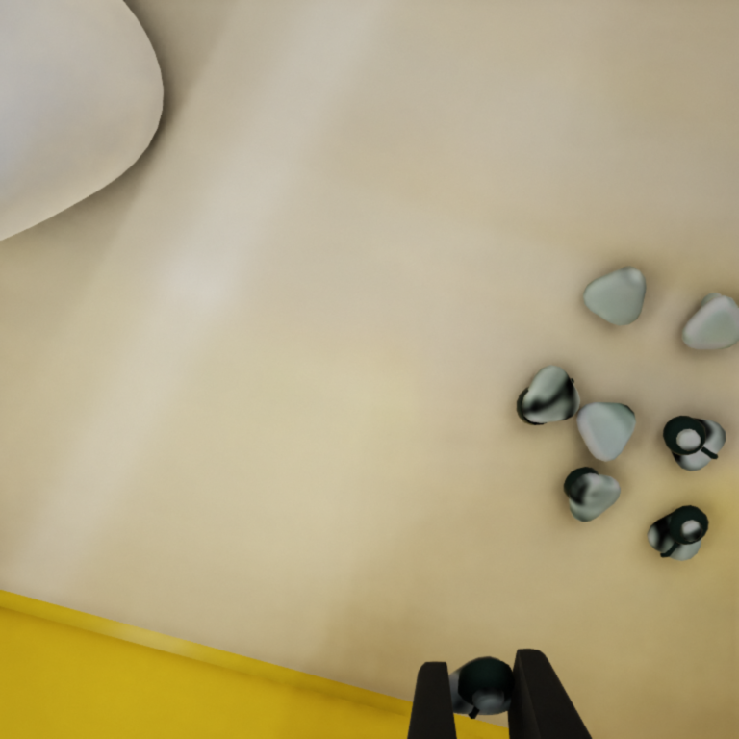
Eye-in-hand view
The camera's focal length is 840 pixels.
### When you look at this picture and think about how far things are from the camera, which would you say is nearer, the point at (466, 683) or the point at (391, 652)? Answer in a sentence.
Of the point at (466, 683) and the point at (391, 652), the one in front from the camera's view is the point at (466, 683).

### When you look at this picture and think about how far things are from the camera, which would you say is nearer, the point at (554, 464) or the point at (469, 63)? Answer in a sentence.
Of the point at (554, 464) and the point at (469, 63), the one in front from the camera's view is the point at (469, 63).

### When you look at this picture and think about how far things are from the camera, which would you say is nearer, the point at (68, 106) or the point at (677, 674)? Answer in a sentence.
Of the point at (68, 106) and the point at (677, 674), the one in front from the camera's view is the point at (68, 106).

### Tell me how far it is between the point at (466, 683) and the point at (677, 674). Report lengths in centimeters. Reply in plain English.
Straight-line distance, the point at (466, 683) to the point at (677, 674): 9.4 cm.

### How far is the point at (106, 138) from me, looking through this camera, in centimeters? Answer in a sentence.
The estimated depth of the point at (106, 138) from the camera is 11.8 cm.

